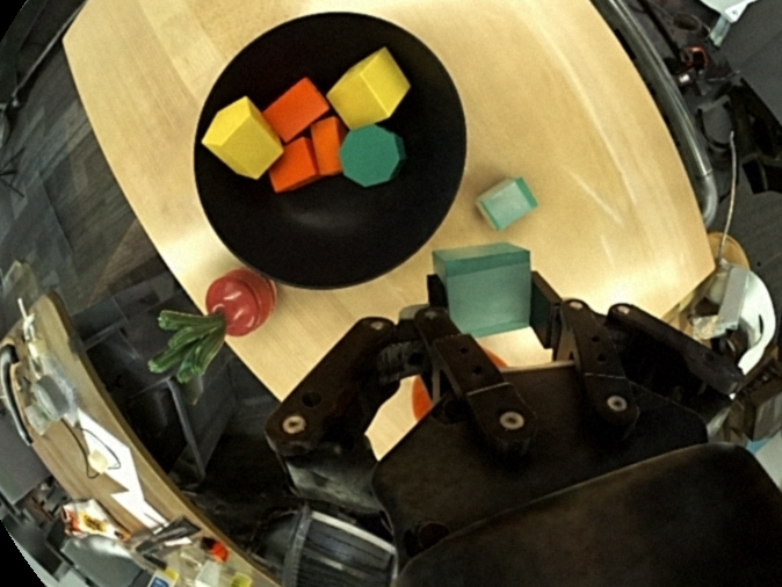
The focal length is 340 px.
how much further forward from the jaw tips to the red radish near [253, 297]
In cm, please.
Around 5.7 cm

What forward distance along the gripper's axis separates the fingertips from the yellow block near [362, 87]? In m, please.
Around 0.057 m

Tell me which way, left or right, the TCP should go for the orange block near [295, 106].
Left

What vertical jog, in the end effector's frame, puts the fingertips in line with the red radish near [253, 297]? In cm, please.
2.9 cm down

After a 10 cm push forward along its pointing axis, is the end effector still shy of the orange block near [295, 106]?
Nope

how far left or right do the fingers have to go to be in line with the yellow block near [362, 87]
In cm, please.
6.2 cm to the left

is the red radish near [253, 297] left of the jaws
Yep

